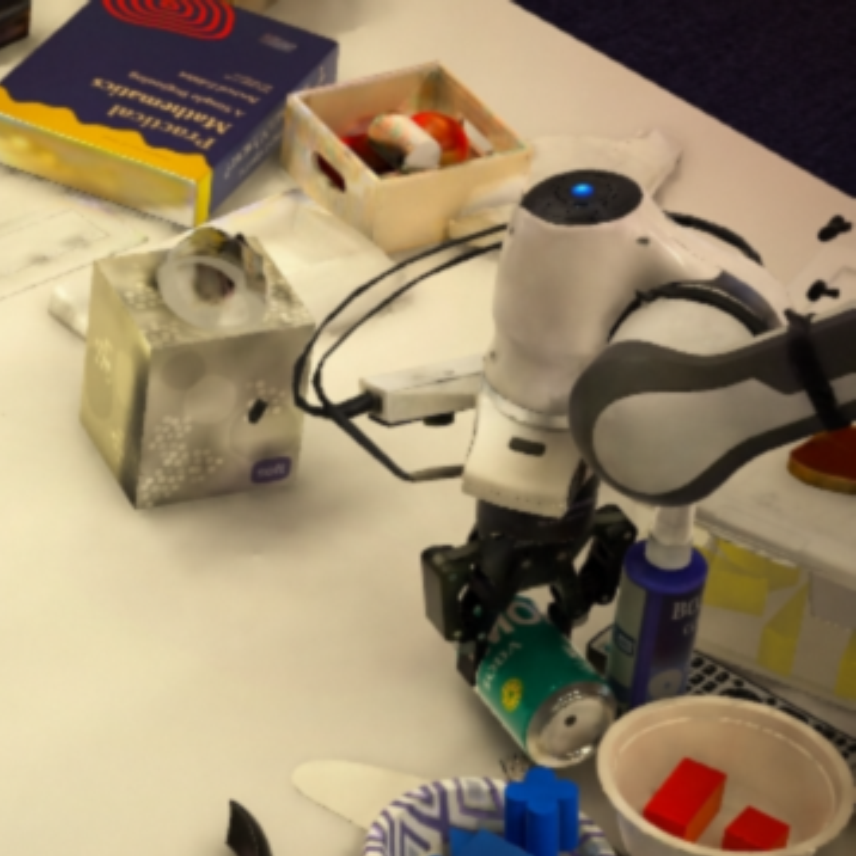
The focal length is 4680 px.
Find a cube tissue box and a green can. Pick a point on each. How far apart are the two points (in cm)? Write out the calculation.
Cube tissue box: at (187, 410), depth ≈ 303.5 cm
Green can: at (558, 716), depth ≈ 285.1 cm
Gap in the image plane ≈ 29.1 cm
Depth gap = 303.5 − 285.1 = 18.4 cm
Total distance = √(gap in the image plane² + depth gap²) = √(29.1² + 18.4²) = 34.4 cm
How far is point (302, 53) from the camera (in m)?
3.477
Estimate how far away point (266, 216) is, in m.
3.322
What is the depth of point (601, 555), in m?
2.902
